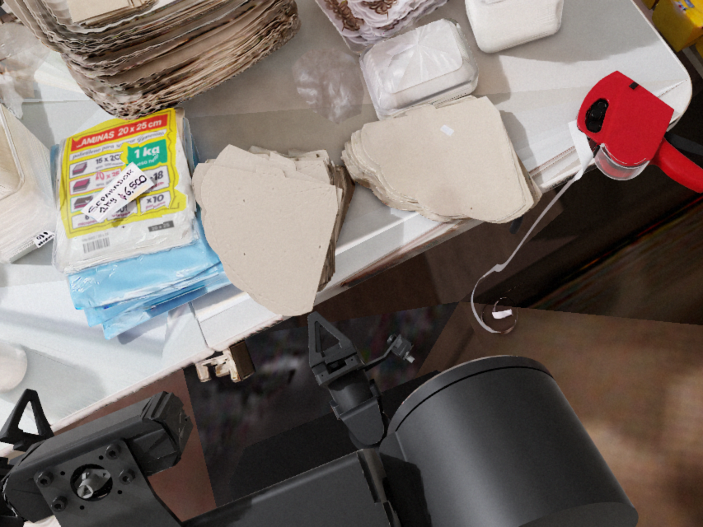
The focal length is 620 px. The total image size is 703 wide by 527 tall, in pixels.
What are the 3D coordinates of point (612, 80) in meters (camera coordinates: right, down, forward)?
(0.428, -0.300, 1.013)

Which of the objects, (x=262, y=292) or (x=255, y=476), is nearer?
(x=262, y=292)

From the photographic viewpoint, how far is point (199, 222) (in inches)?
38.69

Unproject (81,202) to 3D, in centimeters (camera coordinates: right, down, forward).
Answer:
(-44.0, -9.9, 100.4)

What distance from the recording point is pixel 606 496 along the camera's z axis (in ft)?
1.059

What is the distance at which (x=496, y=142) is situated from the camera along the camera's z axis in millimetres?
1008

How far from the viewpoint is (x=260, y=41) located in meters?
1.009

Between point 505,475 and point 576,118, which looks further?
point 576,118

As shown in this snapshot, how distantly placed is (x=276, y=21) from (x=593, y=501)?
86.9cm

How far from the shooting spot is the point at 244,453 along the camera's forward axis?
1.432m

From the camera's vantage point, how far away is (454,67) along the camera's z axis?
100.9 cm

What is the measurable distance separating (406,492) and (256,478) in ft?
3.724

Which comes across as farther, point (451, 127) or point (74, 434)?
point (451, 127)

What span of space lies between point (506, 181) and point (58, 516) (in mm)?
823

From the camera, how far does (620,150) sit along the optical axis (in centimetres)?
97.6

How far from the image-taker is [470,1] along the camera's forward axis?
3.299 ft

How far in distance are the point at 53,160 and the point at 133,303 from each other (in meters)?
0.292
